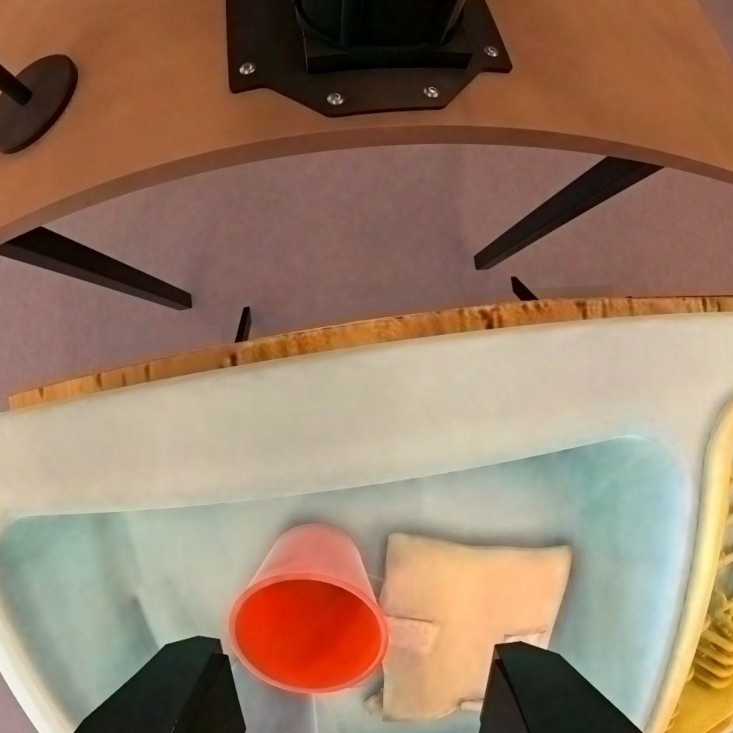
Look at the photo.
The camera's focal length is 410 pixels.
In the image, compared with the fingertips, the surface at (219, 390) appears higher.
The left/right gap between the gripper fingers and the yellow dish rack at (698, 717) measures 16 cm right.
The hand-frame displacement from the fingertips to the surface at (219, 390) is 3 cm left, 6 cm up and 1 cm forward.
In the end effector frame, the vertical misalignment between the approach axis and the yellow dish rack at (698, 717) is 9 cm down.
